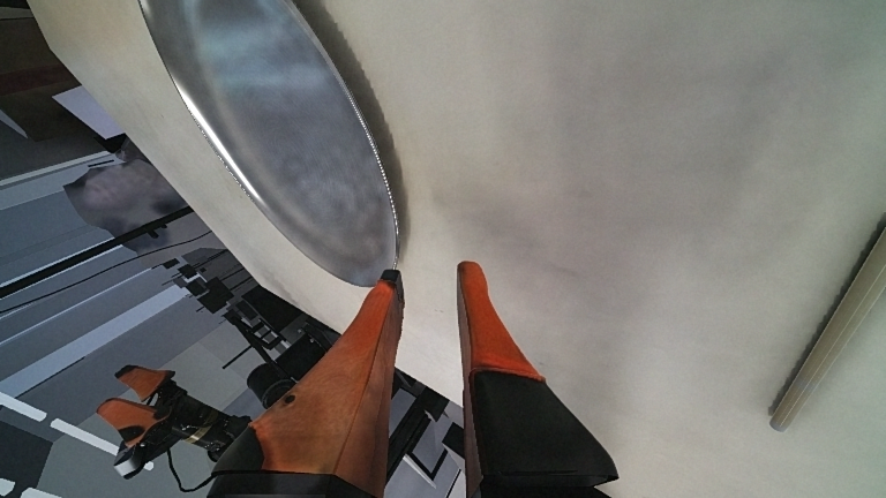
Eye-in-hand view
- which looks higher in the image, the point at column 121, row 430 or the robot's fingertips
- The robot's fingertips.
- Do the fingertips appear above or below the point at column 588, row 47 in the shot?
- Below.
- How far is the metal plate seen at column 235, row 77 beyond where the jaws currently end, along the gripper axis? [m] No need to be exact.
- 0.15m.
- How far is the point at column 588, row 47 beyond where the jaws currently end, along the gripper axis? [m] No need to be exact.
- 0.02m.
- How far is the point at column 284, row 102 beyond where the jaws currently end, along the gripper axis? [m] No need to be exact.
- 0.12m.
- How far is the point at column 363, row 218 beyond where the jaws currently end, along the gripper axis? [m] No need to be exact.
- 0.09m.
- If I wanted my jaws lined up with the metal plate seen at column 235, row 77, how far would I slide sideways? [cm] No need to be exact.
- Left: 15cm.
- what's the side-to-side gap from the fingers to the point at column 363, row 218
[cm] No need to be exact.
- Left: 6cm.
